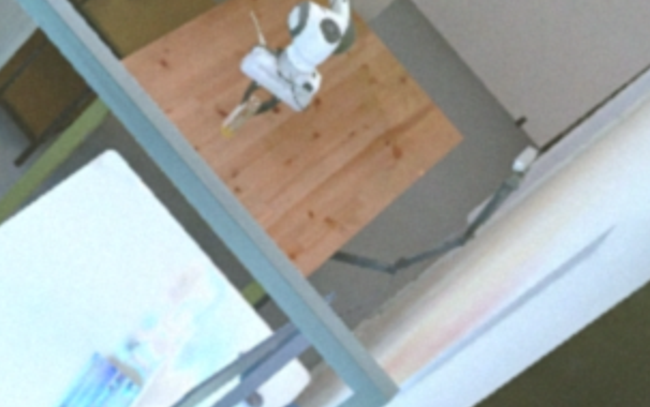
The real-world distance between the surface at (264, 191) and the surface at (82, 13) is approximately 75 cm.
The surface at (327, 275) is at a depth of 610 cm.
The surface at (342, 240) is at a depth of 498 cm.
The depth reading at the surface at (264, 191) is 488 cm.
